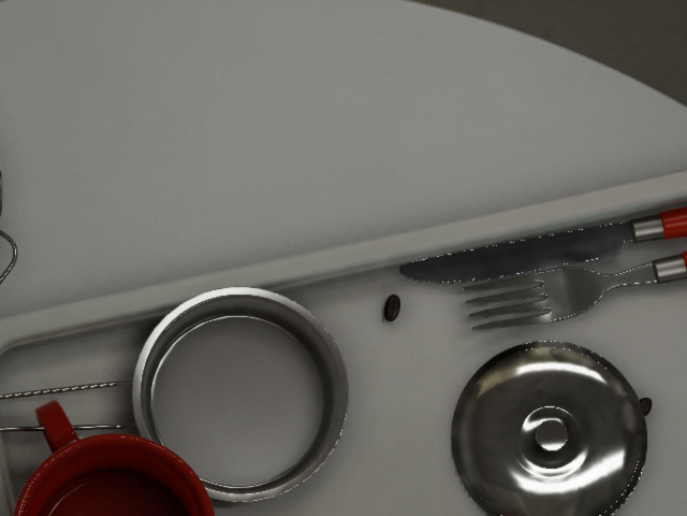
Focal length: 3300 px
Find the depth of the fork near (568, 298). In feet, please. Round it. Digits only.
5
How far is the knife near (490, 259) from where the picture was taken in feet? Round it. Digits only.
5
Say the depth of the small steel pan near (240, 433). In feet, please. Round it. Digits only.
5
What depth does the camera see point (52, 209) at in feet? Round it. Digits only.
5
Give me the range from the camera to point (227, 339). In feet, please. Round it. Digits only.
5
